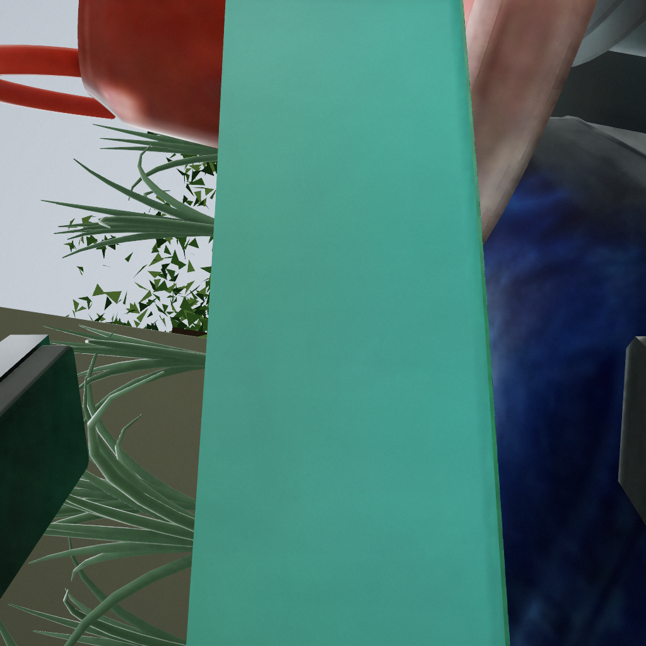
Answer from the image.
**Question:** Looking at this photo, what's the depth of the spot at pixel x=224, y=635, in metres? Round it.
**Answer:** 0.06

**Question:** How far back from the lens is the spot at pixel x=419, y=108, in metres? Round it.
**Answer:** 0.07

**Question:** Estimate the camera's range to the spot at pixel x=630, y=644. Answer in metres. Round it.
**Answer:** 0.22

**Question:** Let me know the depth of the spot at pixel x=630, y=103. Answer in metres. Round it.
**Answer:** 0.49

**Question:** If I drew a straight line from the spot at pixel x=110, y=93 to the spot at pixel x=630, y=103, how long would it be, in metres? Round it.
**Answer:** 0.34

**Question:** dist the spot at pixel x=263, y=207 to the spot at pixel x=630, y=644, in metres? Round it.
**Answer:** 0.21

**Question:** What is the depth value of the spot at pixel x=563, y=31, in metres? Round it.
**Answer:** 0.19

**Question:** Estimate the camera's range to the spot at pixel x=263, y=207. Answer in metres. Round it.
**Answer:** 0.07

